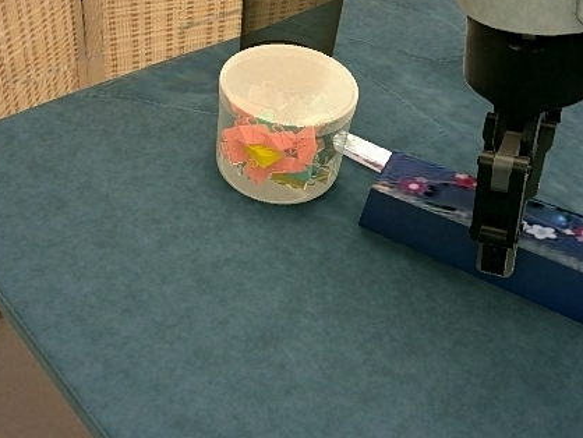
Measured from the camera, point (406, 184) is 482 millimetres away.
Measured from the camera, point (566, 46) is 358 millimetres away.
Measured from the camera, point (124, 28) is 1346 millimetres away.
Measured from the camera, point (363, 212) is 493 millimetres away.
